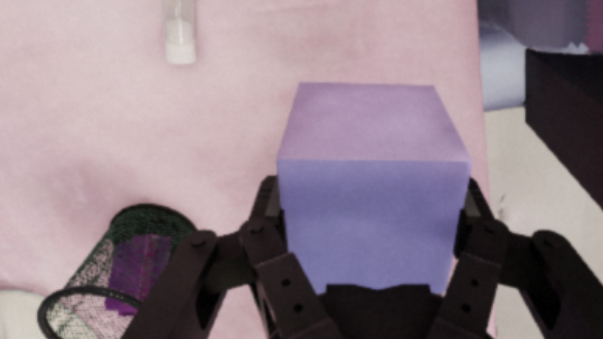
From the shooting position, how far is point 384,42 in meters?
0.262

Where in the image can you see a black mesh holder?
(168, 221)

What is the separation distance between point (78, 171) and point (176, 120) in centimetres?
10.8

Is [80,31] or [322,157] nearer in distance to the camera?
[322,157]

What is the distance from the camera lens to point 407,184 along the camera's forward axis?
13.5 centimetres

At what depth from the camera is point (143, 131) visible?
0.331 meters

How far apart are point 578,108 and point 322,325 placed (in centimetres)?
50.4

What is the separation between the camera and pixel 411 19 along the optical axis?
9.85 inches

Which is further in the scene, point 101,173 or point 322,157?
point 101,173

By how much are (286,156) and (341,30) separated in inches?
6.37

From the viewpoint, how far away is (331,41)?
0.267 metres

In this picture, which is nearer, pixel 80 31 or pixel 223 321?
pixel 80 31

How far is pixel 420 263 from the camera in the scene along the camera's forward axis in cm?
15.7

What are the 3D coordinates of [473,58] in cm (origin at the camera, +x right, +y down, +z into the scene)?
(13.1, -8.4, 26.1)

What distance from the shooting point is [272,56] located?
0.280 m

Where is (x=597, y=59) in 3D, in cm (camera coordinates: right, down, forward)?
(42.1, -15.5, 46.8)

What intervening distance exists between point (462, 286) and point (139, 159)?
1.002 feet

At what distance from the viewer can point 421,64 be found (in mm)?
268
